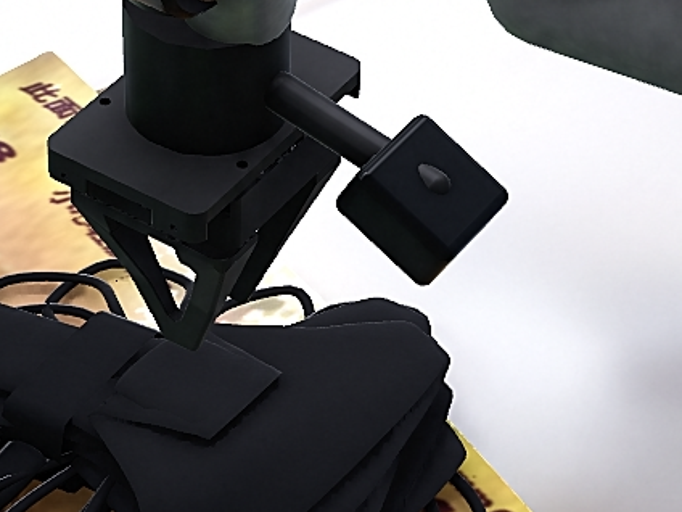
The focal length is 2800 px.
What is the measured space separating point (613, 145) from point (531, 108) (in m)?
0.048

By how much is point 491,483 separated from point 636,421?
7.5 cm

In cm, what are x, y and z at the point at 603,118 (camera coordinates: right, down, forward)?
(12.4, -6.5, 132.2)

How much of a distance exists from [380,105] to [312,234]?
0.338ft

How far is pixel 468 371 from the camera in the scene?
1.184m

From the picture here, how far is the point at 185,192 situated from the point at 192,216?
0.44 inches

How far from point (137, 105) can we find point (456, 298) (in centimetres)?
31.5

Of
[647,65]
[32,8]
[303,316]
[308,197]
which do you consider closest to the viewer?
[647,65]

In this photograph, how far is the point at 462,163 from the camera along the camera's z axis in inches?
36.41

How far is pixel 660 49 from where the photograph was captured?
63.4 cm

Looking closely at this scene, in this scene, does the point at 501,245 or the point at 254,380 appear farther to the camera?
the point at 501,245

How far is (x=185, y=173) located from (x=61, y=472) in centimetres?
21.7

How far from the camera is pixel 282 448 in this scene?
42.51 inches

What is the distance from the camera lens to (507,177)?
128.9cm

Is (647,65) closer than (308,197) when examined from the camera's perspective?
Yes

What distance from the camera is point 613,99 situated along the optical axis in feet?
4.378

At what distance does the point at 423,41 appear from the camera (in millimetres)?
1378

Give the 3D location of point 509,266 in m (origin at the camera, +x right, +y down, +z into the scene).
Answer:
(0.074, 0.005, 1.238)

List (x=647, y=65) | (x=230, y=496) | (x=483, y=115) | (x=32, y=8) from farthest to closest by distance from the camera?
(x=32, y=8), (x=483, y=115), (x=230, y=496), (x=647, y=65)

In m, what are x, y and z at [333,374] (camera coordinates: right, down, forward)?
(-0.003, 0.047, 1.113)

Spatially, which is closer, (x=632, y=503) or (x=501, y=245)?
(x=632, y=503)

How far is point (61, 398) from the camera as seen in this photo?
1.112 meters

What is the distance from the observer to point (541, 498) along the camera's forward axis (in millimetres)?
1122
